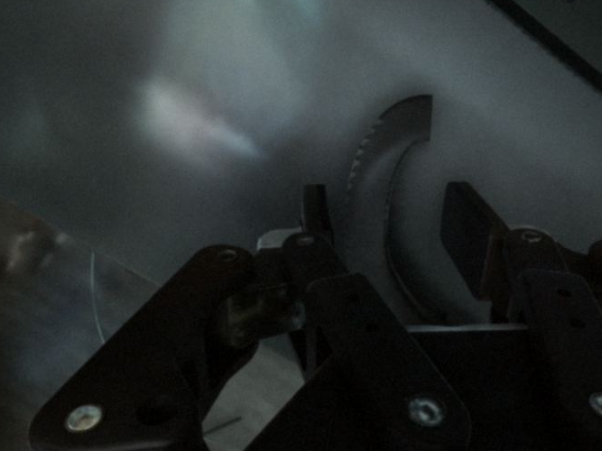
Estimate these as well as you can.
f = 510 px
1. So how far away from us is the spot at pixel (110, 257) in this picture, in cm? Use a full sentence.
The camera depth at the spot at pixel (110, 257) is 18.1 centimeters.
2. I'd like the distance from the camera to the spot at pixel (472, 280). (in cm) Use a full sentence.
The spot at pixel (472, 280) has a depth from the camera of 14.2 centimeters.
3. how far is it the spot at pixel (61, 5) to the spot at pixel (58, 337)
(in cm) Use a full sentence.
The spot at pixel (58, 337) lies at a distance from the spot at pixel (61, 5) of about 96.4 centimeters.
4. Who's closer to the camera, the spot at pixel (415, 263) or the spot at pixel (269, 385)? Use a full sentence.
Between the spot at pixel (415, 263) and the spot at pixel (269, 385), the one that comes first in depth is the spot at pixel (415, 263).
5. If I drew a straight line from the spot at pixel (415, 263) to the spot at pixel (269, 385), how long would it be, in cm? Use a full sentence.
As the crow flies, the spot at pixel (415, 263) to the spot at pixel (269, 385) is 91.3 centimeters.
6. I need to know: is the spot at pixel (58, 337) over 200 centimeters from the camera? Answer yes or no.
no
